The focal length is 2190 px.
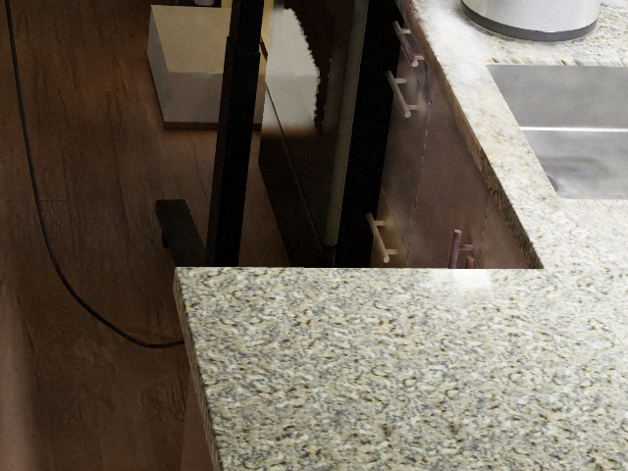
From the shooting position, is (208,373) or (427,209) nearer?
(208,373)

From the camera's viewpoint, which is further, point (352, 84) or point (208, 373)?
point (352, 84)

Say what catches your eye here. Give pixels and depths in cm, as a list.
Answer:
- drawer (398, 197): 415.7 cm
- oven door (322, 87): 437.9 cm

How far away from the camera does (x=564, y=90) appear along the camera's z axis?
151.08 inches

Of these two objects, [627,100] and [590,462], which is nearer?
[590,462]

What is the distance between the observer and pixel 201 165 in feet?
16.966

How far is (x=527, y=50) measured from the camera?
3.826 meters

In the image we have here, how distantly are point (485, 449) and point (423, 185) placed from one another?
4.242ft

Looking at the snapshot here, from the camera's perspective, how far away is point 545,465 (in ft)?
8.922

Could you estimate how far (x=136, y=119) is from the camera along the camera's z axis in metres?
5.345

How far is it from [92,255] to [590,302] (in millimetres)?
1878

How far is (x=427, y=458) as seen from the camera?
2.704 metres

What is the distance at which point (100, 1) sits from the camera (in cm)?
593.8

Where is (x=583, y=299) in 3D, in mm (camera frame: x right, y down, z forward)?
(379, 90, 3089)

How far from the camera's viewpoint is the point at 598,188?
12.134ft

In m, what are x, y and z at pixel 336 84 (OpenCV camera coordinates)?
(0.043, -0.292, 4.256)

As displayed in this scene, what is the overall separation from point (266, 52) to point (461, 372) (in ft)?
9.755

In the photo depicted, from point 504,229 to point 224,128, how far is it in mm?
875
